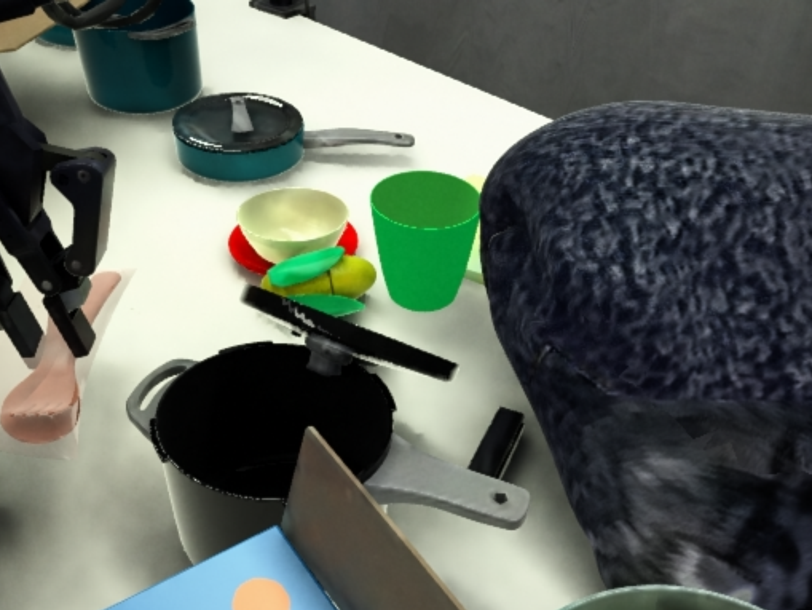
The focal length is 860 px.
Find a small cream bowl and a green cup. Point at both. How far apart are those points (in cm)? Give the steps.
Small cream bowl: at (291, 233), depth ≈ 66.9 cm
Green cup: at (428, 225), depth ≈ 64.0 cm
Difference in the image plane ≈ 10.8 cm
Depth difference = 66.9 − 64.0 = 2.9 cm
Distance = √(difference in the image plane² + depth difference²) = √(10.8² + 2.9²) = 11.2 cm
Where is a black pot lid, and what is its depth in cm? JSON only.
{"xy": [319, 329], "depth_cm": 39.8}
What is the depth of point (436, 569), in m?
0.46
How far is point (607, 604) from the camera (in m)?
0.35
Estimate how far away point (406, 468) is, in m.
0.41
